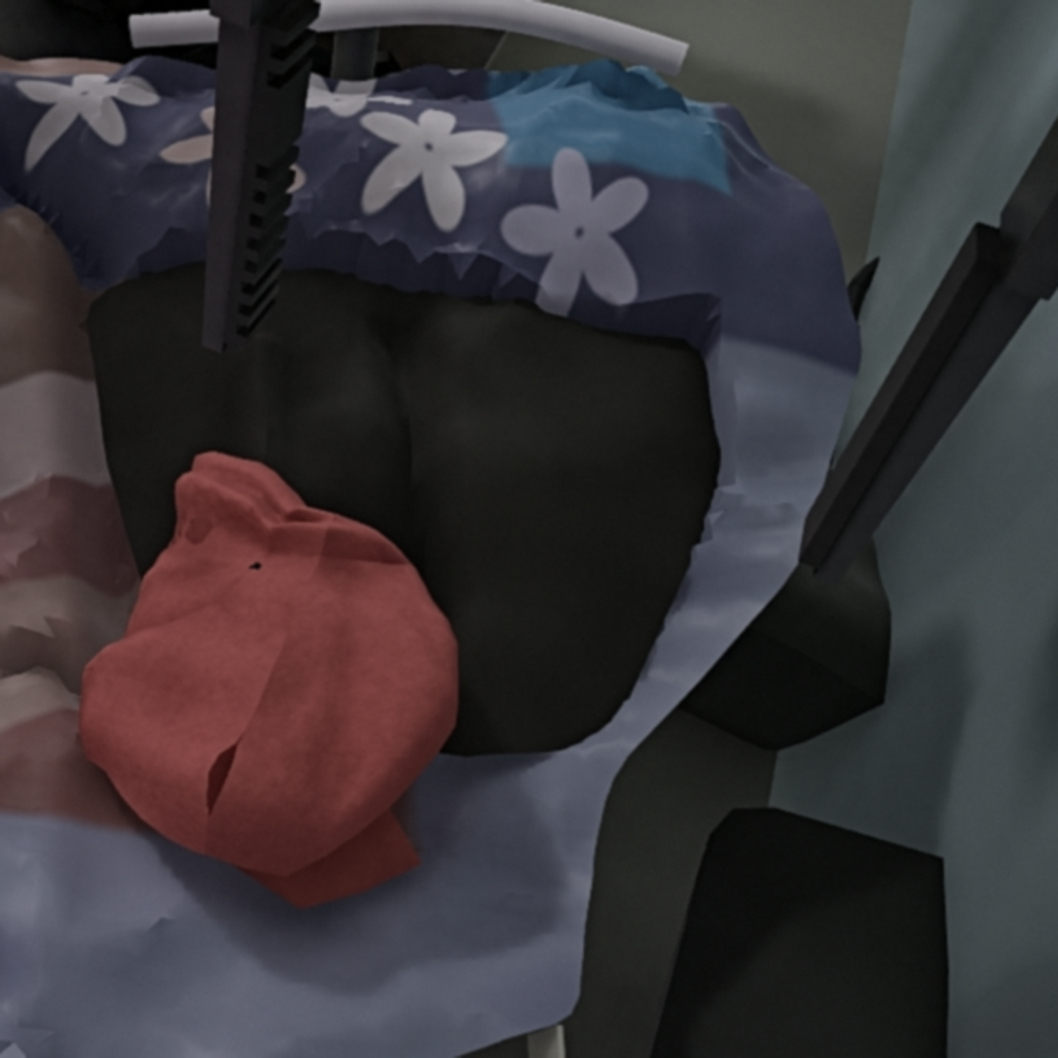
The span of the red cloth from edge to edge is nine centimetres.
